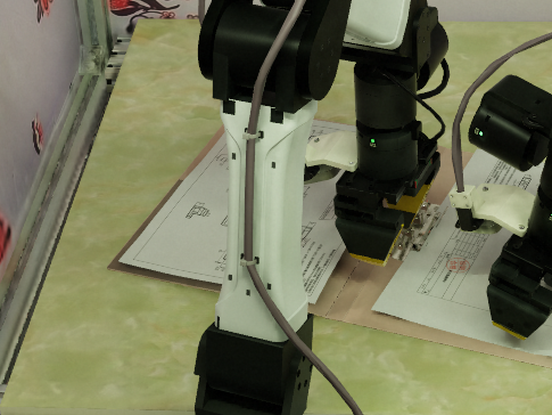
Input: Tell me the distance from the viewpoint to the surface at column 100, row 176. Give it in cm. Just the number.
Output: 178
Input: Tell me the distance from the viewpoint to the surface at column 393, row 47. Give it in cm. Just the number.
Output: 141
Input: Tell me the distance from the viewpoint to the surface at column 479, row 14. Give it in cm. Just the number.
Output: 200
